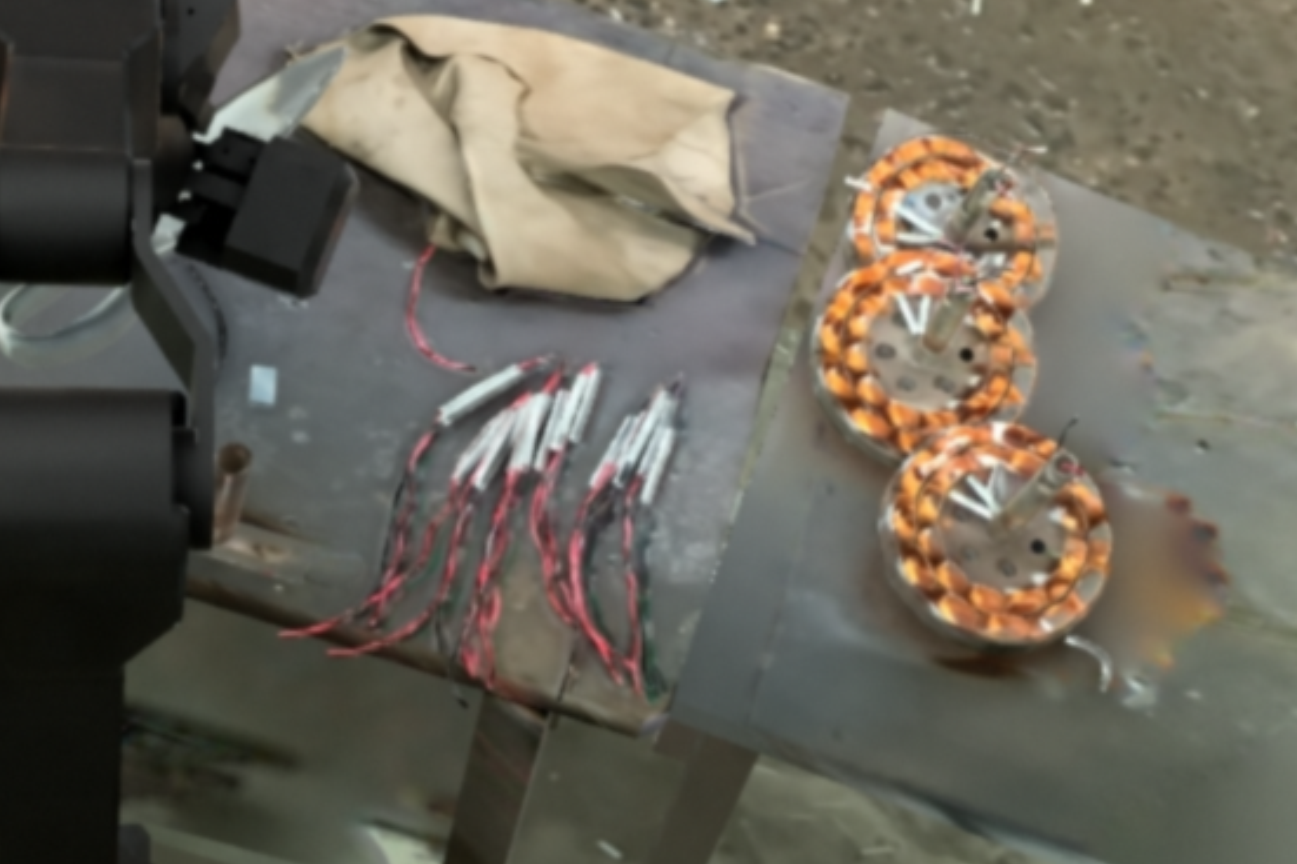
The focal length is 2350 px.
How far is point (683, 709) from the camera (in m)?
1.154
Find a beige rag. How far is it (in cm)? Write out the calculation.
Location: (533, 217)
Edge pixels: (304, 131), (731, 195)
Size in pixels = sqrt((731 - 304)**2 + (195 - 131)**2) = 432 px
Physical size ~ 23.4 cm
Distance = focal length * physical size / size in pixels = 2350 * 23.4 / 432 = 127.3 cm
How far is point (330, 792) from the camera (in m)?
1.326
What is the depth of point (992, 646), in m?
1.190
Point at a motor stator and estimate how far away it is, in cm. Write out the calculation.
Location: (1003, 542)
Edge pixels: (966, 423), (1023, 651)
Size in pixels = sqrt((1023 - 966)**2 + (651 - 423)**2) = 235 px
Physical size ~ 12.3 cm
Distance = focal length * physical size / size in pixels = 2350 * 12.3 / 235 = 123.0 cm
